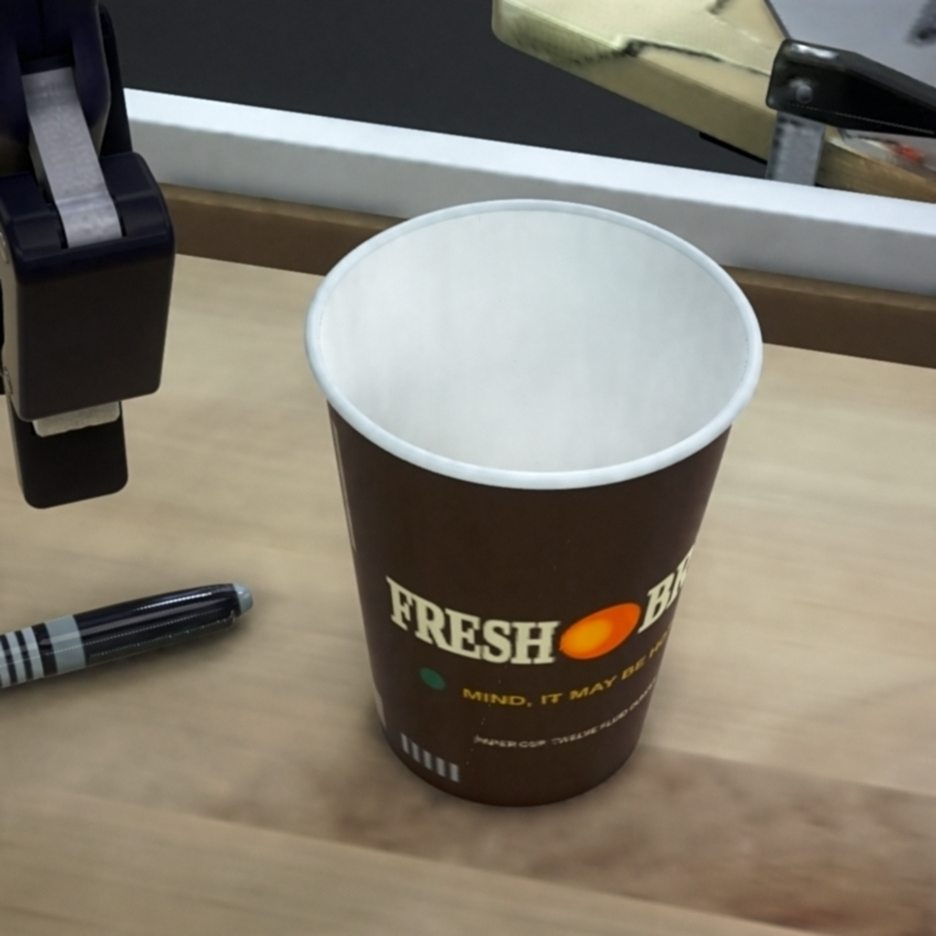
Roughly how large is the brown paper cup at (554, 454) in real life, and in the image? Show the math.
Physical size: about 12.5 cm
Endpoints: (504, 200), (618, 770)
Size in pixels = sqrt((618 - 504)^2 + (770 - 200)^2) = 581 px
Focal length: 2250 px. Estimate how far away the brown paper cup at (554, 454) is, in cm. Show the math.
Distance = focal length * physical size / size in pixels = 2250 * 12.5 / 581 = 48.4 cm
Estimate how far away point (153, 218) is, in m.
0.374
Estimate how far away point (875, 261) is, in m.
0.741
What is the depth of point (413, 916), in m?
0.465
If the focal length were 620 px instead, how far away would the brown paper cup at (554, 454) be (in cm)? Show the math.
Distance = focal length * physical size / size in pixels = 620 * 12.5 / 581 = 13.3 cm
